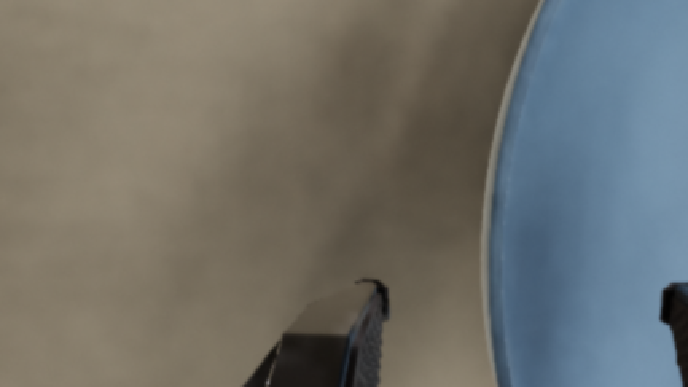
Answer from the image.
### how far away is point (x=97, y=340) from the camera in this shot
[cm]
19.2

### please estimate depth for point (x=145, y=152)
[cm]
19.1

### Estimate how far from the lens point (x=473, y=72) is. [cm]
24.8

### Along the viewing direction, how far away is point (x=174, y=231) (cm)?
19.8

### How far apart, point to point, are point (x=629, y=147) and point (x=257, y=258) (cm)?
9.6

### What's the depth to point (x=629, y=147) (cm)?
17.1

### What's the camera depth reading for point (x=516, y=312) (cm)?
15.9

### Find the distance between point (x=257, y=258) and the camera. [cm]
21.3

